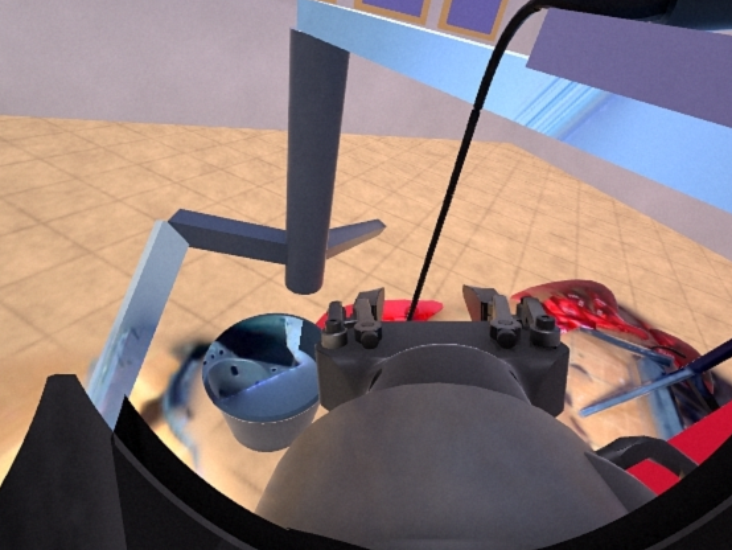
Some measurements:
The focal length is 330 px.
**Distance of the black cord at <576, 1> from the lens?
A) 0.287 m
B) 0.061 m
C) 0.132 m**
C

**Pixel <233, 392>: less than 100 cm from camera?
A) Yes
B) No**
A

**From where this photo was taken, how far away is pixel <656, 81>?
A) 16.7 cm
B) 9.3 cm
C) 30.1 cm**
B

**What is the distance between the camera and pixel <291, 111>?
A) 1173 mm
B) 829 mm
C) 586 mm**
C

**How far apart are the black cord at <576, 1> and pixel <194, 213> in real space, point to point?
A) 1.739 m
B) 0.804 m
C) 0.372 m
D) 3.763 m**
B

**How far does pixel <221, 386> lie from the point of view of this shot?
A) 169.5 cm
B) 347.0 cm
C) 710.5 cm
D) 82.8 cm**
D

